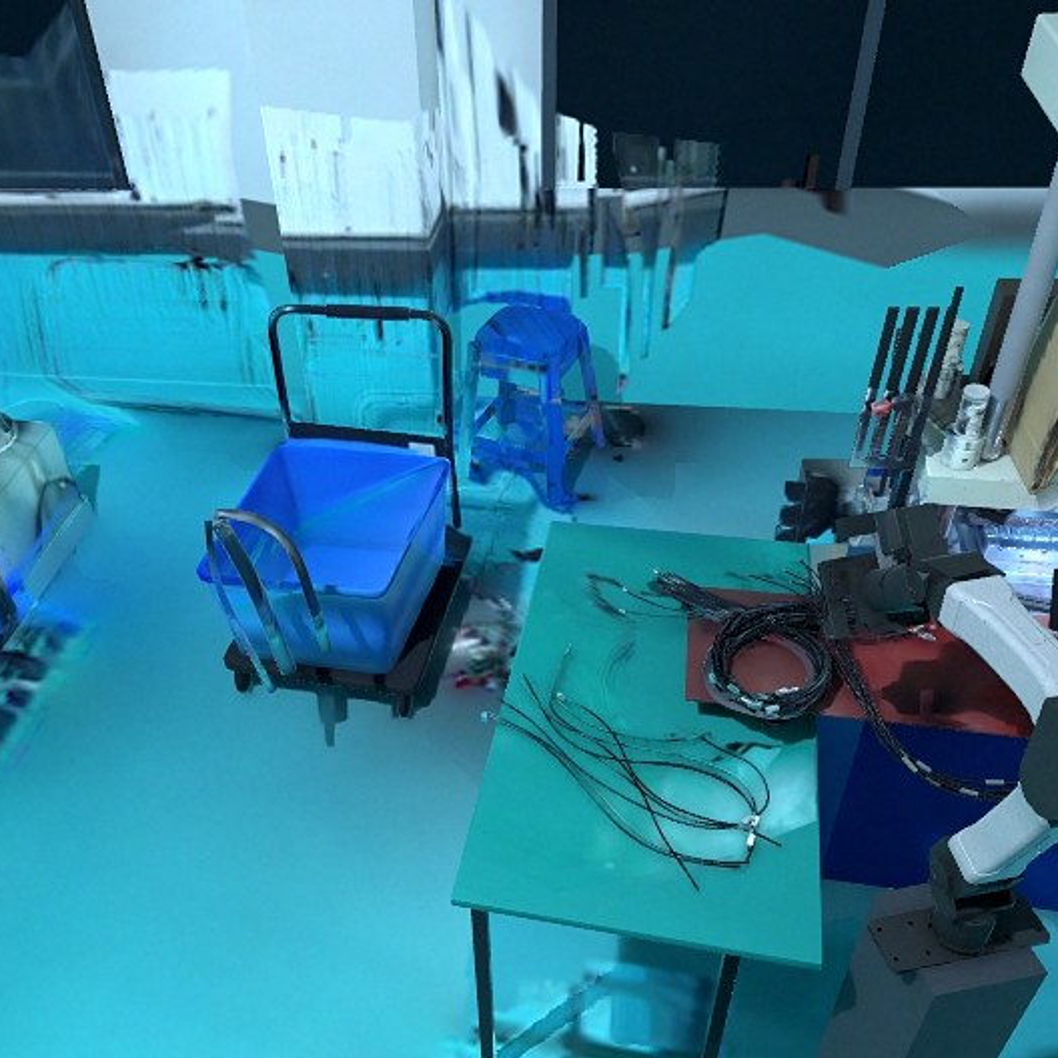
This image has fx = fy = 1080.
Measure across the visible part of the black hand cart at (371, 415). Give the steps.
True size ~ 46.7 cm
Edge pixels: (282, 420), (452, 412)
Size in pixels = sqrt((452 - 282)**2 + (420 - 412)**2) = 170 px
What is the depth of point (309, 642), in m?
2.62
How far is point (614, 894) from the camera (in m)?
1.46
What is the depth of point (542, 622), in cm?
185.7
